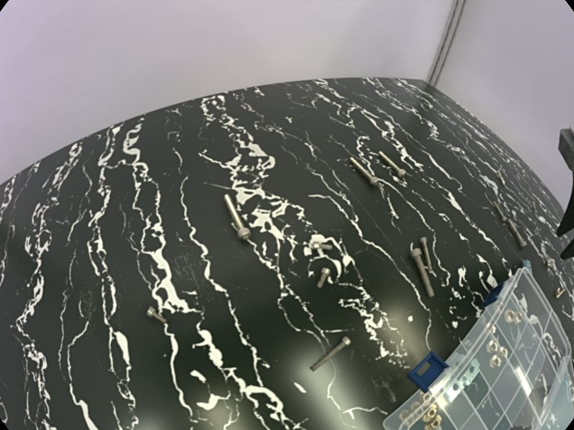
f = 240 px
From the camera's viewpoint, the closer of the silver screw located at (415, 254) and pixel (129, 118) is the silver screw located at (415, 254).
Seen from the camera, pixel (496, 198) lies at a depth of 27.0 cm.
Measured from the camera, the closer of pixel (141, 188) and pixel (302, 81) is pixel (141, 188).
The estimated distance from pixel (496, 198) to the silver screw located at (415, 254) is 22.3 cm.
